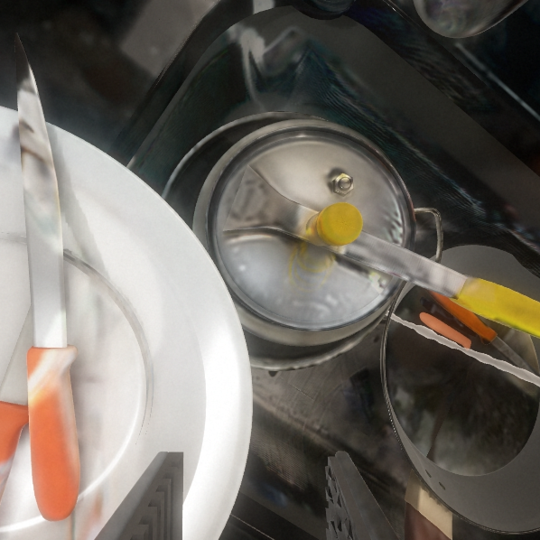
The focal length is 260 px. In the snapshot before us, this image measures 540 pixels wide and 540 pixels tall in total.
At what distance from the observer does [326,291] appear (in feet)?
0.616

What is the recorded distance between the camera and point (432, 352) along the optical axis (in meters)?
0.296

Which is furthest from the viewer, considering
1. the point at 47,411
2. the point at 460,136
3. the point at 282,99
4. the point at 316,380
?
the point at 316,380

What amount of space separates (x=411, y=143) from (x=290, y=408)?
0.328 meters

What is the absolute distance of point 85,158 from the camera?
0.102 meters

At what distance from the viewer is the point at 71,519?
0.408ft

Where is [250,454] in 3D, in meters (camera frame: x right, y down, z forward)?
(-0.019, 0.182, 0.256)

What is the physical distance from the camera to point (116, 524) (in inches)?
1.91

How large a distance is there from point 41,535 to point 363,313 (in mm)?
220

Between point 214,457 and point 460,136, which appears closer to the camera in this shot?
point 214,457

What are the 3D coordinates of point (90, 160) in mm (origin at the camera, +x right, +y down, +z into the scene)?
(-70, -42, 102)

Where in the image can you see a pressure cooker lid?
[305, 174]

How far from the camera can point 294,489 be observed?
253 mm

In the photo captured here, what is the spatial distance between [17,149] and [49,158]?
0.016 meters

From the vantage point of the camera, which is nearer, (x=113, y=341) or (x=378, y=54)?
(x=113, y=341)

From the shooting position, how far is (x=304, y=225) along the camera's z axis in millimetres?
170

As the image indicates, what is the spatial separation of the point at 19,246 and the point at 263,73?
0.243 meters

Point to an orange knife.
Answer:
(55, 410)

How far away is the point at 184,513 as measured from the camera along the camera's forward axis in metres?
0.114
